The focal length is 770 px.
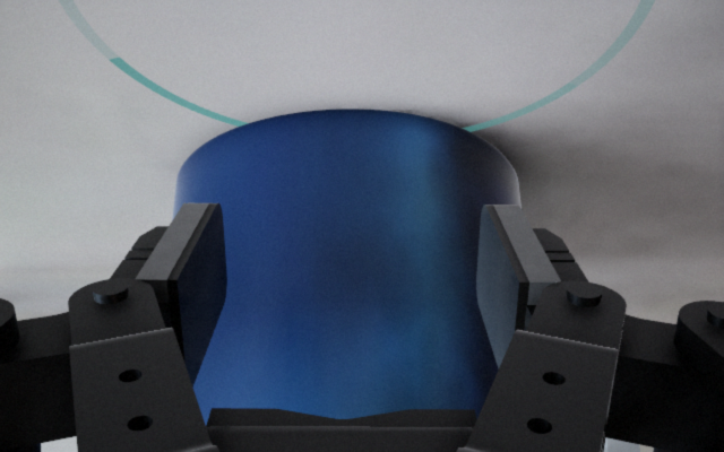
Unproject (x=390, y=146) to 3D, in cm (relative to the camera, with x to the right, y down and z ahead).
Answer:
(0.7, -2.0, 19.1)

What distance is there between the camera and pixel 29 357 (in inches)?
4.17

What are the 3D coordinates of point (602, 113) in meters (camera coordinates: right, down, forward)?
(0.062, -0.029, 0.197)

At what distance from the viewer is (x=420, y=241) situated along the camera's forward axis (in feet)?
0.60

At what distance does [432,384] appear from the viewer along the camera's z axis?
17.1cm

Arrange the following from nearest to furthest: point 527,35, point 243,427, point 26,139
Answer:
point 243,427 < point 527,35 < point 26,139

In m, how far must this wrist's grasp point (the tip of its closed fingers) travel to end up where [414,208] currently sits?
0.04

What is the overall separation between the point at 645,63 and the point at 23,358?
0.14m

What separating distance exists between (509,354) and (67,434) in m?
0.07

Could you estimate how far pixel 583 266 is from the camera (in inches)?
12.03

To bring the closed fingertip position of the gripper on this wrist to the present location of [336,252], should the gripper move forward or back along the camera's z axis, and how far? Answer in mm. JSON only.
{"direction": "forward", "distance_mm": 25}

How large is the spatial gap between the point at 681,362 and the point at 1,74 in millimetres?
158

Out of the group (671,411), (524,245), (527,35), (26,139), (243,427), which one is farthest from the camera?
(26,139)

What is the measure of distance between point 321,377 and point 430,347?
0.084 ft

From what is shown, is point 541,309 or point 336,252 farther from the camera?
point 336,252

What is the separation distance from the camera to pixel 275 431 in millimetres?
85

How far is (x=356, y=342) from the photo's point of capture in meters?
0.17

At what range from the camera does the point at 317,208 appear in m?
0.18

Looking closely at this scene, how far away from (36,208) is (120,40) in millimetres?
106

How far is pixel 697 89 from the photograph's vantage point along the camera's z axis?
7.36 inches

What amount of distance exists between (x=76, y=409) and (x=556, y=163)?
0.17 meters

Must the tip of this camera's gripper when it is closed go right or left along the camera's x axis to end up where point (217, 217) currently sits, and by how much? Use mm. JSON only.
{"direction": "left", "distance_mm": 26}

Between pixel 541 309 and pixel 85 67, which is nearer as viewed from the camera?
pixel 541 309

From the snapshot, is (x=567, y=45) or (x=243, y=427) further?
(x=567, y=45)

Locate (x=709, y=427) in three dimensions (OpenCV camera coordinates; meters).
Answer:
(0.048, 0.028, 0.106)

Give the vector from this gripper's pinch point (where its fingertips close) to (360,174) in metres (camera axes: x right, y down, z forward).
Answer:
(0.002, -0.018, 0.033)

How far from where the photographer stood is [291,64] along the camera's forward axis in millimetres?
177
